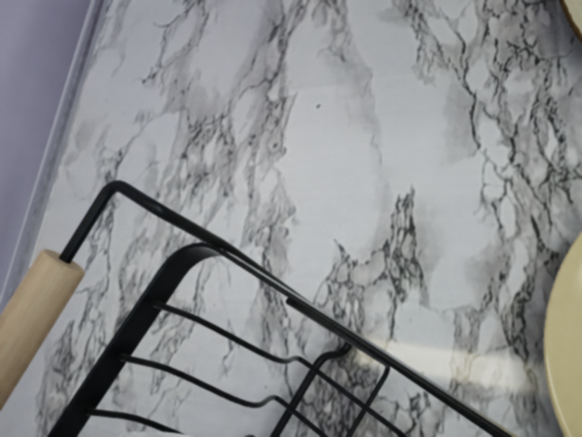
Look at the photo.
Is the point at (333,337) more distant from the camera than 20 centimetres? Write 1 for yes and 0 for no. 1
Which lies at the greater depth: the black wire dish rack at (20,350) or the point at (78,100)? the point at (78,100)
Looking at this photo, what's the depth of the point at (177,142)? Don't use digits. fifty-two centimetres
What's the length of the vector from the black wire dish rack at (20,350) to the point at (177,142)? Don't use digits. twenty-nine centimetres
Can you tell how far the point at (302,206) is from the camera? Don't use digits. forty-four centimetres
Looking at this photo, what's the depth of the point at (382,413)? Don't use digits. thirty-seven centimetres
